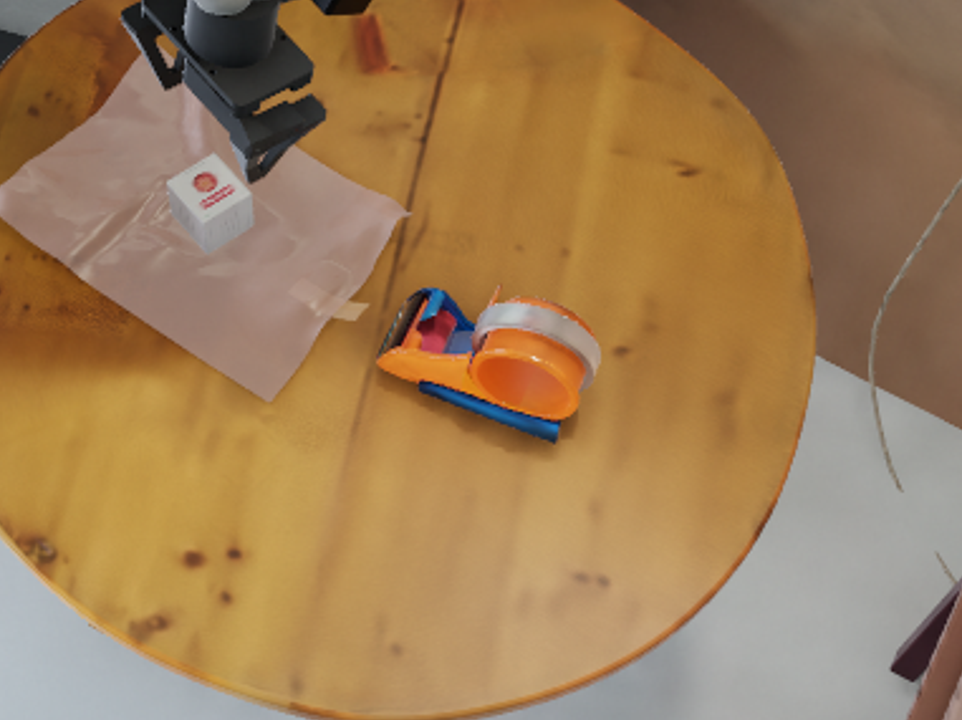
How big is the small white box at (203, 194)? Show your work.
Real span ≈ 6.0 cm
Opposite edges: (183, 172), (238, 234)
Span in pixels = √((238 - 183)² + (234 - 172)²) = 83 px
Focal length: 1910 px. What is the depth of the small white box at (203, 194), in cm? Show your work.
Depth = focal length × real span / span in pixels = 1910 × 6.0 / 83 = 138.1 cm
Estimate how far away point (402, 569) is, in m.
1.327
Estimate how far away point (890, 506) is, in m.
2.032
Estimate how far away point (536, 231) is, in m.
1.449
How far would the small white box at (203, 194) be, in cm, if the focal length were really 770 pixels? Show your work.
Depth = focal length × real span / span in pixels = 770 × 6.0 / 83 = 55.7 cm
